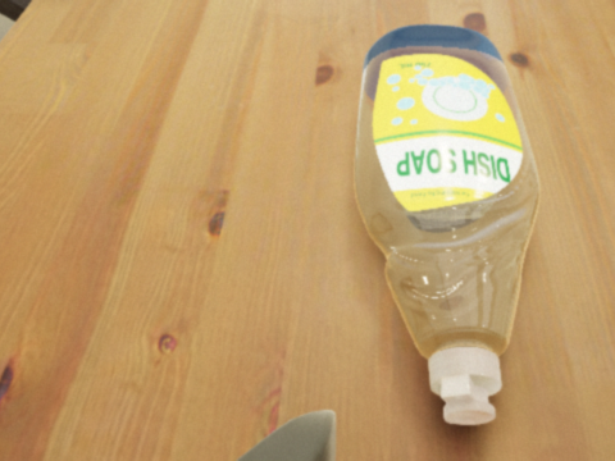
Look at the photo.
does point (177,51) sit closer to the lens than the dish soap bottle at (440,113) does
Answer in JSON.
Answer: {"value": false}
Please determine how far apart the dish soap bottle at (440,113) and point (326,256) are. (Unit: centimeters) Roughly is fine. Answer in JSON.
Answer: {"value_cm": 10}
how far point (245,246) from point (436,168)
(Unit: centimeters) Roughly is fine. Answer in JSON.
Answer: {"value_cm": 12}
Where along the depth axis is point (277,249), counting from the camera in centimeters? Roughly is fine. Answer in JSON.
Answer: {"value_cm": 30}
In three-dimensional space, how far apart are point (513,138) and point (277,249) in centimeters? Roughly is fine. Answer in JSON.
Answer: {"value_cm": 15}
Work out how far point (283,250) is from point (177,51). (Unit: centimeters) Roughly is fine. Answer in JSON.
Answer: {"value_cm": 23}
